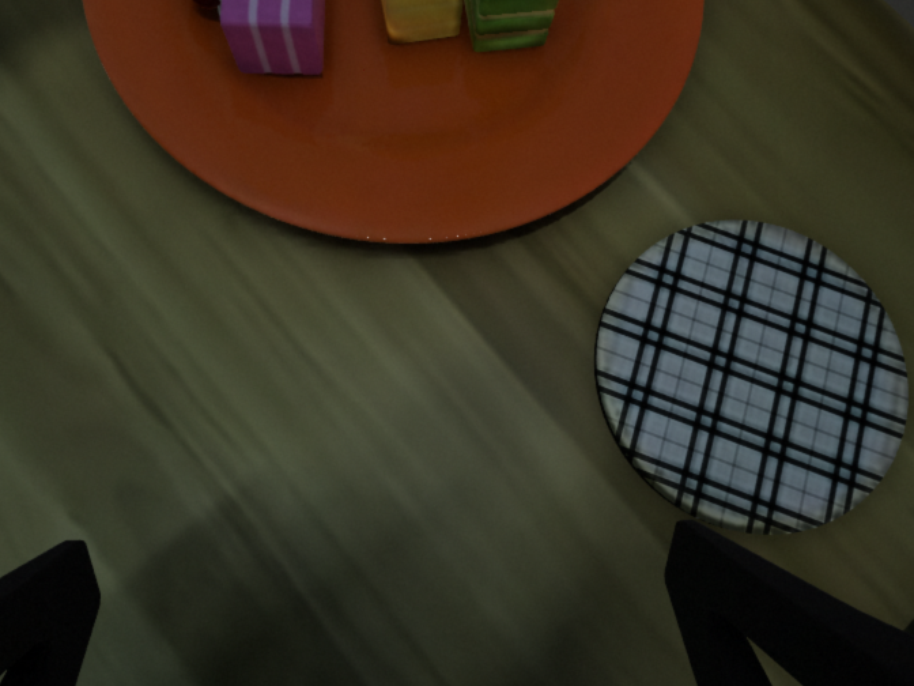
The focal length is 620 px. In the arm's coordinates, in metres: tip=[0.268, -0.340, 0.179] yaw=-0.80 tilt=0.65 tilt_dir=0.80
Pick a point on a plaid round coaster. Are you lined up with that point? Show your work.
Plaid round coaster: at (801, 400)
Where the gripper would land if it went straight down: (398, 517)
Gap right in the image ≈ 0.137 m
Gap up in the image ≈ 0.035 m
Image right, in the arm's axes = (cos(yaw), sin(yaw)) = (cos(-0.80), sin(-0.80)) = (0.697, -0.717)
Image up, in the arm's axes = (-sin(yaw), cos(yaw)) = (0.717, 0.697)
Move = gap right * image right + gap up * image up = 0.137 * (0.697, -0.717) + 0.035 * (0.717, 0.697) = (0.121, -0.074) m
New position = tip + move = (0.268, -0.340) + (0.121, -0.074) = (0.389, -0.414) m
Length of the move = sqrt(0.121^2 + (-0.074)^2) = 0.142 m
Lined up (within 0.02 m)? 0.142 >= 0.02, so no
